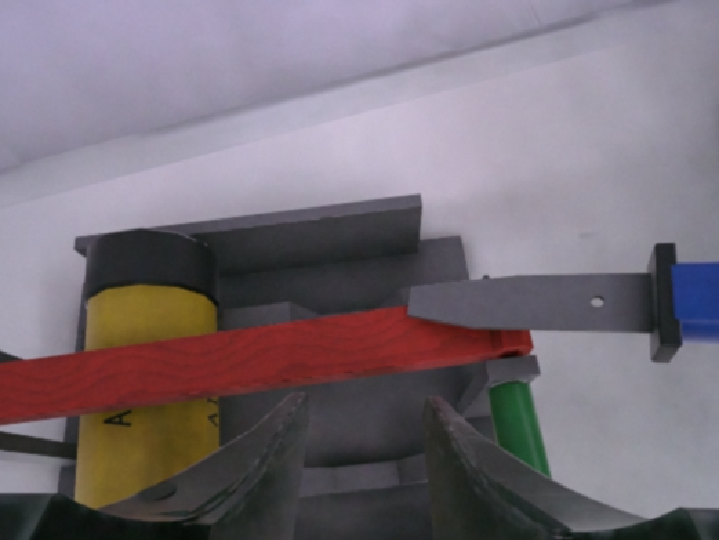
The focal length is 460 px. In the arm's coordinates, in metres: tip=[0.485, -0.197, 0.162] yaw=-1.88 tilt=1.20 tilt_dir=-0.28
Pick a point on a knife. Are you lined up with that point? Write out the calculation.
Knife: at (701, 290)
Going straight down, the gripper lands at: (378, 438)
Gap right in the image ~ 0.101 m
Gap up in the image ~ 0.028 m
Image right, in the arm's axes = (cos(yaw), sin(yaw)) = (cos(-1.88), sin(-1.88)) = (-0.304, -0.953)
Image up, in the arm's axes = (-sin(yaw), cos(yaw)) = (0.953, -0.304)
Move = gap right * image right + gap up * image up = 0.101 * (-0.304, -0.953) + 0.028 * (0.953, -0.304) = (-0.004, -0.105) m
New position = tip + move = (0.485, -0.197) + (-0.004, -0.105) = (0.481, -0.302) m
Distance to move = sqrt((-0.004)**2 + (-0.105)**2) = 0.105 m
Lined up (within 0.02 m)? 0.105 >= 0.02, so no
